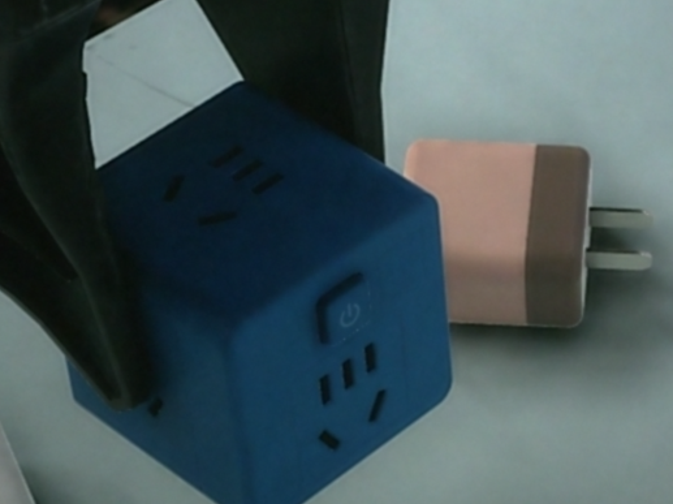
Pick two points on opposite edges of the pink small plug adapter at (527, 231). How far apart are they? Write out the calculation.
Physical span ≈ 4.5 cm
Edge pixels: (523, 325), (531, 143)
Span in the image = √((531 - 523)² + (325 - 143)²) = 182 px
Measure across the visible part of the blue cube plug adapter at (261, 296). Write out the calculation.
Physical span ≈ 7.9 cm
Edge pixels: (148, 454), (365, 152)
Span in the image = √((365 - 148)² + (454 - 152)²) = 372 px
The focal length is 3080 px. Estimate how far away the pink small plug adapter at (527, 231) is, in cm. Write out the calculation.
Distance = focal length · physical span / span in the image = 3080 · 4.5 / 182 = 76.2 cm
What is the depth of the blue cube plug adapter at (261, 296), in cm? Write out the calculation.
Distance = focal length · physical span / span in the image = 3080 · 7.9 / 372 = 65.4 cm
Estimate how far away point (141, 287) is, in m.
0.617
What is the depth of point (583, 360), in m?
0.745
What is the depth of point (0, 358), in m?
0.746
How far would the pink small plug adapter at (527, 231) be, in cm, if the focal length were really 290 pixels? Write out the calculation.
Distance = focal length · physical span / span in the image = 290 · 4.5 / 182 = 7.2 cm
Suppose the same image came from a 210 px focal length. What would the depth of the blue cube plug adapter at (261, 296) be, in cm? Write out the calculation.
Distance = focal length · physical span / span in the image = 210 · 7.9 / 372 = 4.5 cm
